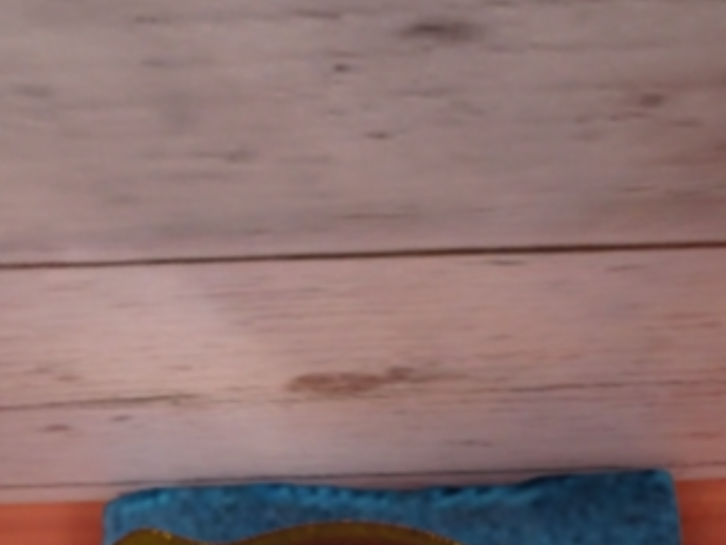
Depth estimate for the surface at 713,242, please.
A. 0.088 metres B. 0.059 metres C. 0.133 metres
C
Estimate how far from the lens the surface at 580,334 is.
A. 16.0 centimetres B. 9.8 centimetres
A
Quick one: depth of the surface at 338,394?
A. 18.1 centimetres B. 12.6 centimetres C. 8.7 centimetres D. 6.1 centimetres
A
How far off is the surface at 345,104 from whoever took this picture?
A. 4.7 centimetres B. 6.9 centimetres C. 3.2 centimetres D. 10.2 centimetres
D
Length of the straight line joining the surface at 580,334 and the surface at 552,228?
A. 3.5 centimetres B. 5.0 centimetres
A
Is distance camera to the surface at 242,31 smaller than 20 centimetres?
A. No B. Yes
B
